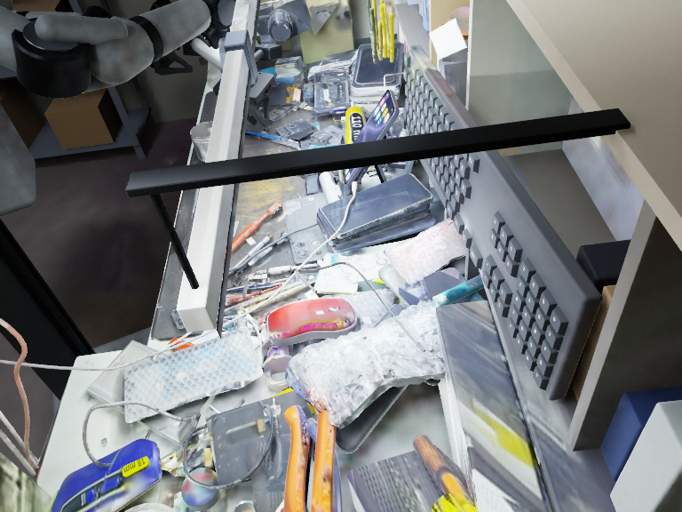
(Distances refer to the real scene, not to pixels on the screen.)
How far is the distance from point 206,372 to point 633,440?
483 mm

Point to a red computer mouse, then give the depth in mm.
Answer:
[315, 321], 713 mm

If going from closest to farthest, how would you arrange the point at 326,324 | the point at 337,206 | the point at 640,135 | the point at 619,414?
the point at 640,135 < the point at 619,414 < the point at 326,324 < the point at 337,206

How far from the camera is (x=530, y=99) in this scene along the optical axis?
70.0 cm

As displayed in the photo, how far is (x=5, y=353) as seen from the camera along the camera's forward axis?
205.0cm

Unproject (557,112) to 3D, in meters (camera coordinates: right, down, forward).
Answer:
(0.271, -0.180, 0.716)

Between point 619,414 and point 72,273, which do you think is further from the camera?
point 72,273

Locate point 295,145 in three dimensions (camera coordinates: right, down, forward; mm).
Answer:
(-87, -211, 1090)

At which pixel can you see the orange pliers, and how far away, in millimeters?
[296, 420], 587 millimeters

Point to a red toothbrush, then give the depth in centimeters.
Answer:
(238, 240), 90.4 centimeters

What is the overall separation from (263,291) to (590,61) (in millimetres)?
552

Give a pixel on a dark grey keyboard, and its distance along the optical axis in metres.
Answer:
[487, 217], 0.570 metres

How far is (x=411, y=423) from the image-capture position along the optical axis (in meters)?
0.662

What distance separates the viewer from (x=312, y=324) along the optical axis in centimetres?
71.1

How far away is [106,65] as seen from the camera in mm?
743

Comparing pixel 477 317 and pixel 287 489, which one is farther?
pixel 477 317

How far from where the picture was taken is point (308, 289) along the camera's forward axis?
32.58 inches

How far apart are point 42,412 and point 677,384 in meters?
1.929

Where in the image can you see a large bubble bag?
(325, 375)

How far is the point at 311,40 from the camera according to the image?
1.300m

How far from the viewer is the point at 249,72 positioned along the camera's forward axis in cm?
68.4

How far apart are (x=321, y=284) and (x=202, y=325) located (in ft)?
1.363
